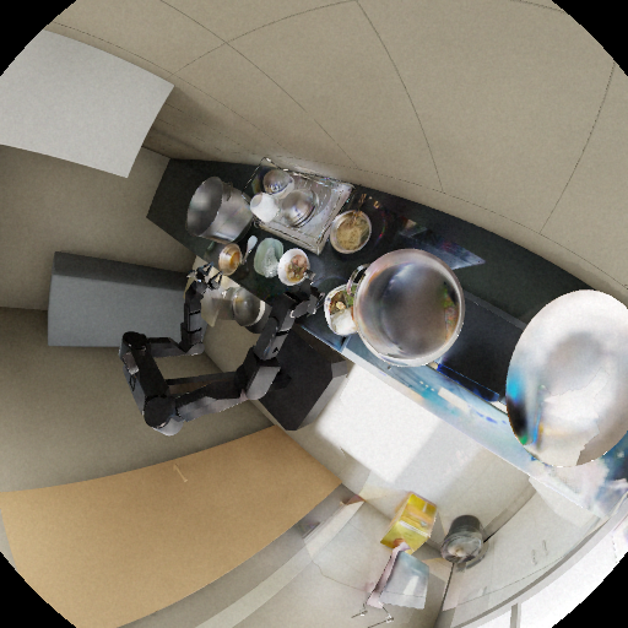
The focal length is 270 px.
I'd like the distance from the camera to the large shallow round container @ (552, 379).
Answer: 0.55 metres
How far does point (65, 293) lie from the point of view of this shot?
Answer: 1.39 metres
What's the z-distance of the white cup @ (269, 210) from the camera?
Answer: 1.12 metres
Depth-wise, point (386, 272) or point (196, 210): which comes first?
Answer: Point (386, 272)
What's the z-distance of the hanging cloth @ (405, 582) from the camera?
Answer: 0.88 metres
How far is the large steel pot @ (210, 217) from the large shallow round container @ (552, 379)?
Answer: 1.68 metres
